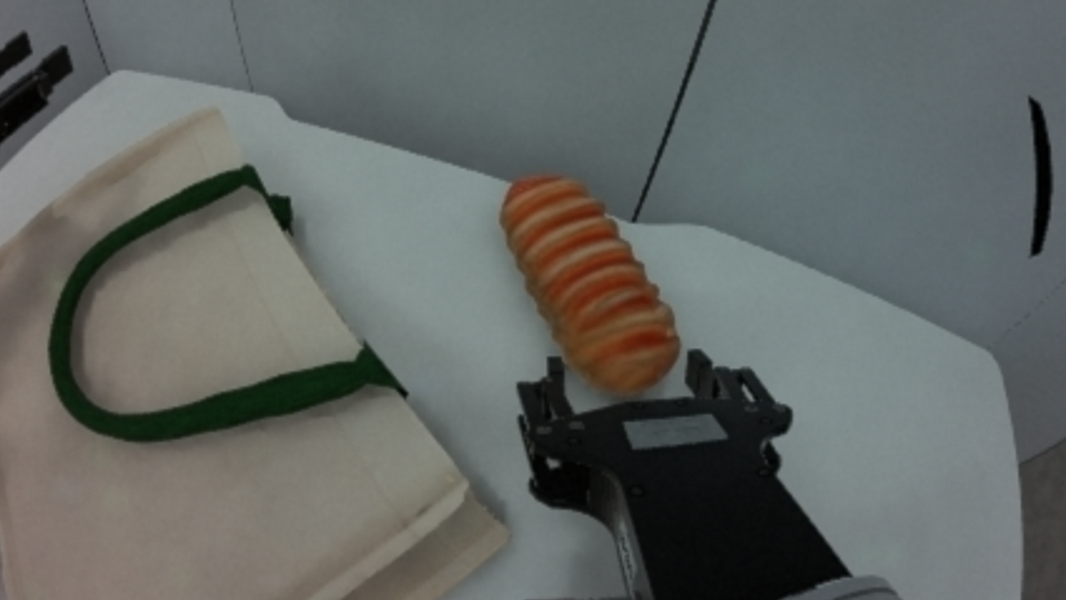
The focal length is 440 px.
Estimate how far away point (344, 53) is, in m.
0.31
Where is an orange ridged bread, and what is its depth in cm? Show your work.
Location: (593, 272)
Endpoints: (537, 313), (632, 253)
Apparent size = √((632 - 537)² + (313 - 253)²) = 112 px
Physical size ≈ 6.3 cm
Depth = focal length · physical size / apparent size = 440 · 6.3 / 112 = 24.8 cm
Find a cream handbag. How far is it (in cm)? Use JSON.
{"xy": [204, 417], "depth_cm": 12.8}
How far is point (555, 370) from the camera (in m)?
0.18
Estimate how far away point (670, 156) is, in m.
0.29
